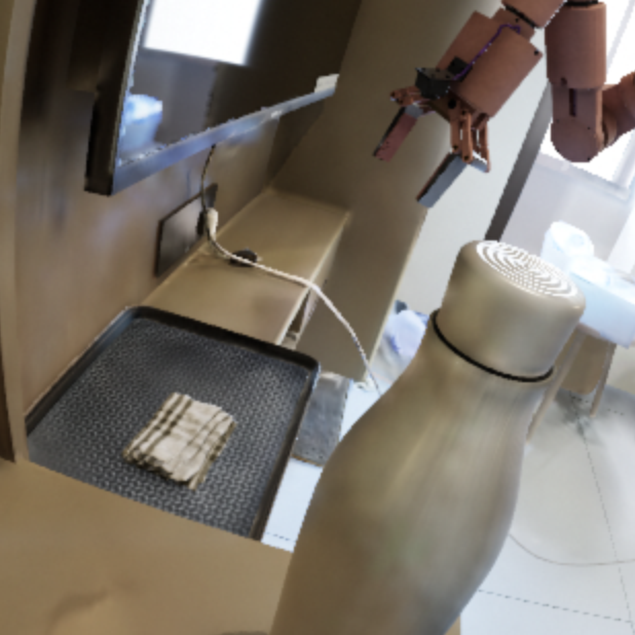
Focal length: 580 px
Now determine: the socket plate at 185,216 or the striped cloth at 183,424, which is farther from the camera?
socket plate

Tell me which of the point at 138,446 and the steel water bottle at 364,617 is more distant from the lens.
point at 138,446

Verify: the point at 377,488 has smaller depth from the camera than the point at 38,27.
yes

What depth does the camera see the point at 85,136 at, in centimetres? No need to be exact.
54

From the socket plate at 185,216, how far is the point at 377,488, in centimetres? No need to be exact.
77

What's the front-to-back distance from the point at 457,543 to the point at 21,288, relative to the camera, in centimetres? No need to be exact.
31

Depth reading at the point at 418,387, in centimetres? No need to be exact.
20

